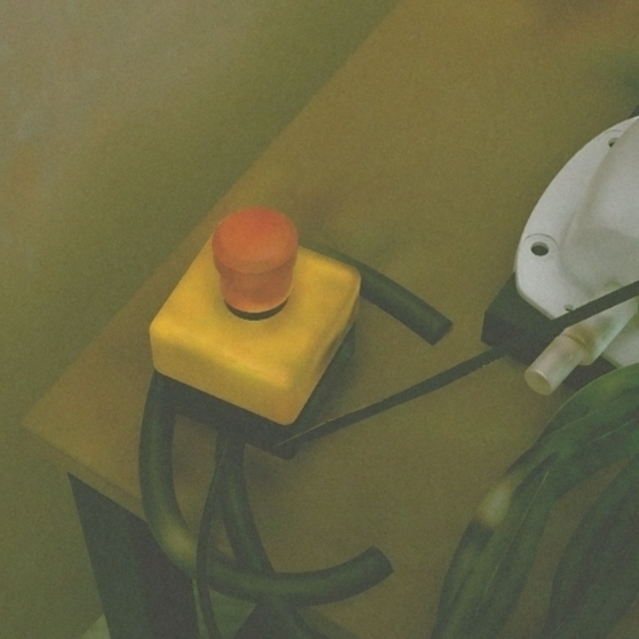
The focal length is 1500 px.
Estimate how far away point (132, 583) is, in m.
0.82
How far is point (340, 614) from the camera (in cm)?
64.6
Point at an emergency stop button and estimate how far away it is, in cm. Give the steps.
Position in the image: (282, 326)
Edge pixels: (199, 422), (315, 252)
Size in the image = sqrt((315 - 199)^2 + (422 - 252)^2) = 206 px
Actual size: about 9.6 cm
Distance from the camera = focal length * actual size / size in the image = 1500 * 9.6 / 206 = 69.9 cm
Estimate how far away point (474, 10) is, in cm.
85.7
